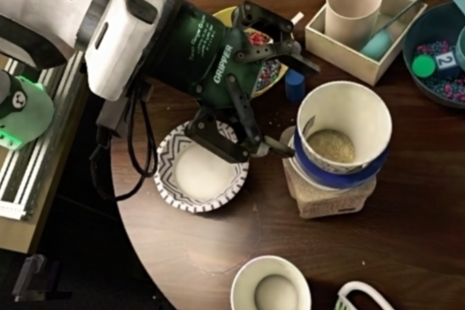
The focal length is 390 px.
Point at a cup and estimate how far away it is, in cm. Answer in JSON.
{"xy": [339, 106], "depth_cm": 42.0}
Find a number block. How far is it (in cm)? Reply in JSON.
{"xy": [451, 69], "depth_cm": 56.3}
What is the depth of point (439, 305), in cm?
47.9
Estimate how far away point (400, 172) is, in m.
0.554
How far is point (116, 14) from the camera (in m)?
0.261
